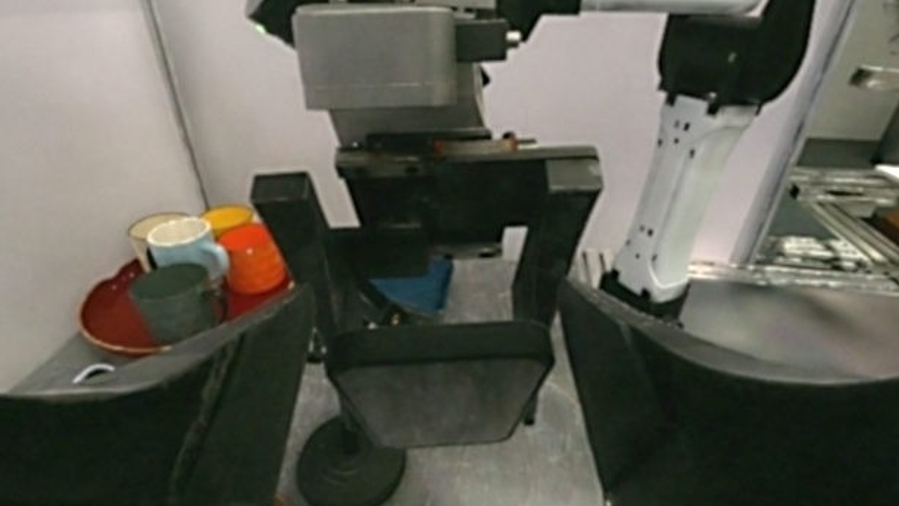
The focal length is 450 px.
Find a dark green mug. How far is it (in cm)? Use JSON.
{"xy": [159, 296], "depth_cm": 63.3}
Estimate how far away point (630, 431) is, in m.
0.100
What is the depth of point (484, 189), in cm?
18.0
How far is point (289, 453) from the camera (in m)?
0.481
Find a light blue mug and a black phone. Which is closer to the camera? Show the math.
Light blue mug: at (162, 239), depth ≈ 67.9 cm
Black phone: at (440, 394), depth ≈ 17.0 cm
Depths: 17.0 < 67.9
Answer: black phone
